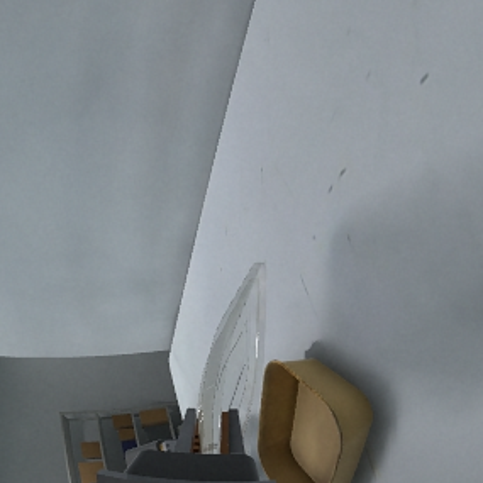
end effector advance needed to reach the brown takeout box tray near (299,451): 14.2cm
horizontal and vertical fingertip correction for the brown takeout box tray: right by 8.4cm / down by 18.1cm
